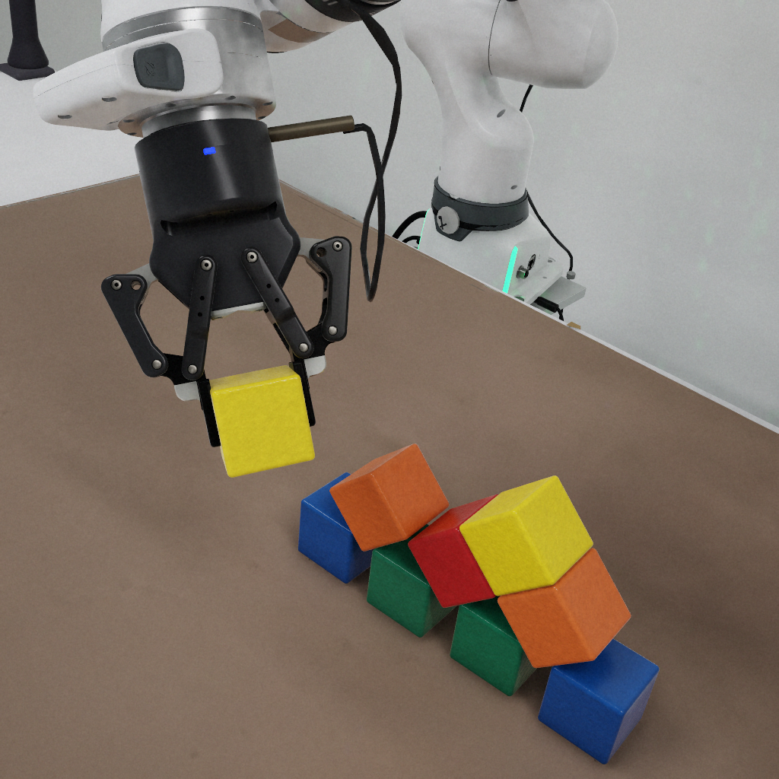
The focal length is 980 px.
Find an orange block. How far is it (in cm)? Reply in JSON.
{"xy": [385, 495], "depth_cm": 62.8}
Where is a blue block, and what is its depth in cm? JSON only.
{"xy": [608, 704], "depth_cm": 56.5}
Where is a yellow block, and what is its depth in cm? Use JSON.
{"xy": [247, 417], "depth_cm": 53.2}
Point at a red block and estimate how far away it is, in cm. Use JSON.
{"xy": [434, 549], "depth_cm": 61.1}
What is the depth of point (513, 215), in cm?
121.9
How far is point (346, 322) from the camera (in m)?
0.555
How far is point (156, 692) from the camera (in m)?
0.599
